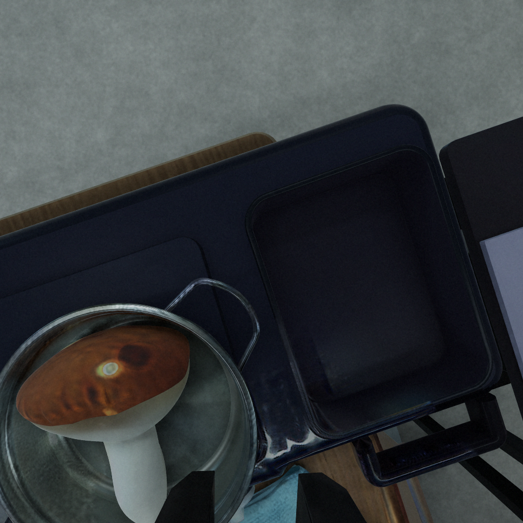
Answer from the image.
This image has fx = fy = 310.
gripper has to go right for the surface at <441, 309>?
Yes
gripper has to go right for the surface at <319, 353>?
Yes
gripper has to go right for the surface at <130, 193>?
No
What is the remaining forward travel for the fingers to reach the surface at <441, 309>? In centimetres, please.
~9.0 cm
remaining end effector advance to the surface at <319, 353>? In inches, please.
~3.7 in
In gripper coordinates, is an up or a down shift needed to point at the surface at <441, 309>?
Up
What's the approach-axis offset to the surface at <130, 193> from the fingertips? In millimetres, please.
~72 mm
